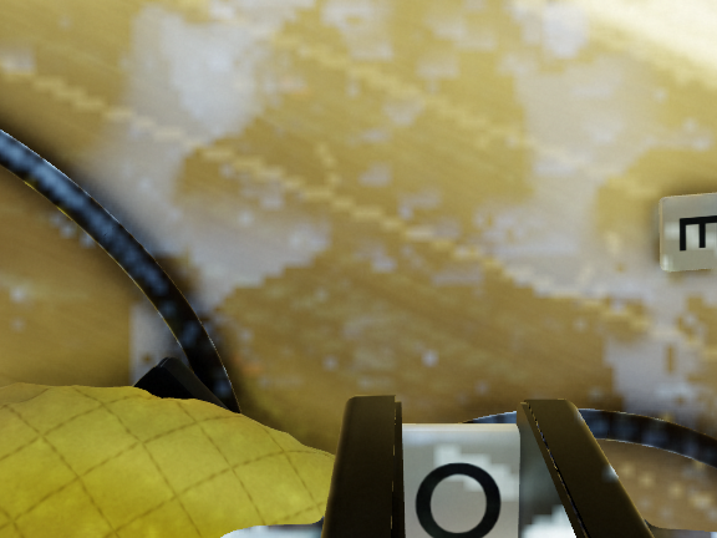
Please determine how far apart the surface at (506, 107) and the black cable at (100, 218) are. 0.103 metres
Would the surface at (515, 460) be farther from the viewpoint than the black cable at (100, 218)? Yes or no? no
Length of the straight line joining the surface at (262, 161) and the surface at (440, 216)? 0.047 metres
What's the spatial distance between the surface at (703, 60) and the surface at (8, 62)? 0.169 metres
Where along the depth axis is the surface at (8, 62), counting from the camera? 0.194 metres
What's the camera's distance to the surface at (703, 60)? 0.187 metres
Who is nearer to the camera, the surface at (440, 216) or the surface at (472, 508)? the surface at (472, 508)
